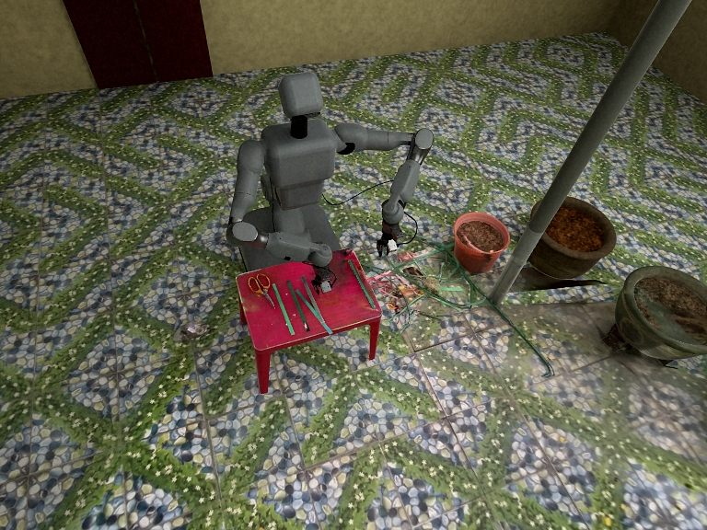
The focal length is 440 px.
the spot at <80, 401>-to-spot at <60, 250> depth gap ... 0.6 m
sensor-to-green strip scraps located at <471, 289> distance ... 2.9 m
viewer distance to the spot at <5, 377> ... 2.3 m
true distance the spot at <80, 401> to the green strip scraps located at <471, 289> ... 2.3 m
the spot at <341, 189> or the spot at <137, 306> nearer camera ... The spot at <137, 306>
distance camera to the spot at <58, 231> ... 2.9 m
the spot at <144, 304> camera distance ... 2.6 m
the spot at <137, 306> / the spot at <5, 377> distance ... 0.7 m
